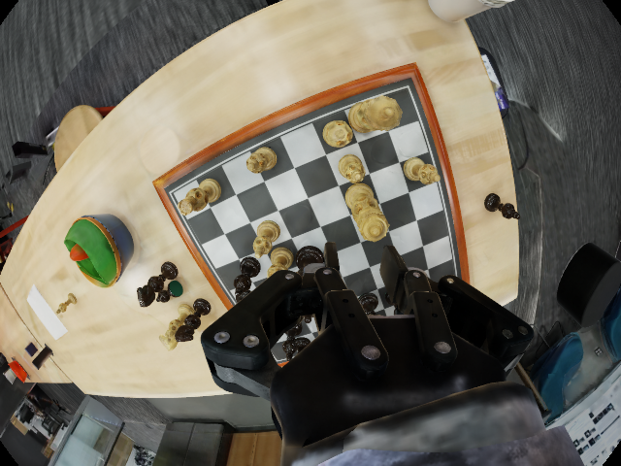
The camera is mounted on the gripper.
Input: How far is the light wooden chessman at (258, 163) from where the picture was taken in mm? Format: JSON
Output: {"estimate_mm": 237}
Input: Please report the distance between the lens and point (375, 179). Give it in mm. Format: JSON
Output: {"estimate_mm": 295}
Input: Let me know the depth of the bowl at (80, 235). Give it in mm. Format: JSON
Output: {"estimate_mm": 275}
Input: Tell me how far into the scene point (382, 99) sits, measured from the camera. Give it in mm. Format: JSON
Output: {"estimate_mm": 169}
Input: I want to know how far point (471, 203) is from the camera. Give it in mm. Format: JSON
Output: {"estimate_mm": 323}
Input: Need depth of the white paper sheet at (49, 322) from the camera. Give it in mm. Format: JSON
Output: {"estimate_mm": 465}
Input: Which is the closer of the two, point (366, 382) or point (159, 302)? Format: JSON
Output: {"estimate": "point (366, 382)"}
